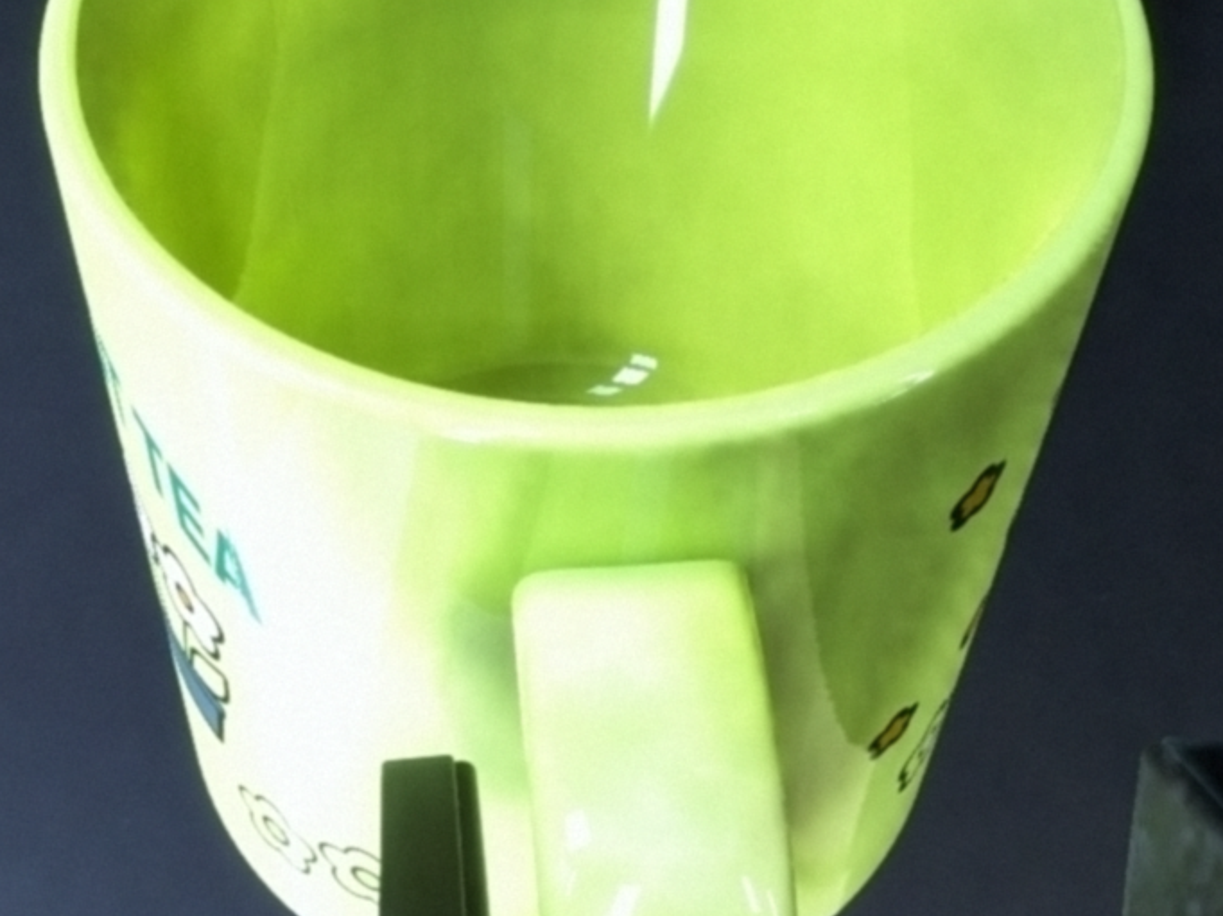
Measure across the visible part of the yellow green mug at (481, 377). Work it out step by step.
Physical size ~ 7.9 cm
Edges: (70, 231), (998, 562)
Size in the image = sqrt((998 - 70)**2 + (562 - 231)**2) = 985 px
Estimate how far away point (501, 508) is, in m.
0.147
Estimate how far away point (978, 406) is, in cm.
15.2
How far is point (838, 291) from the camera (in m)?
0.225
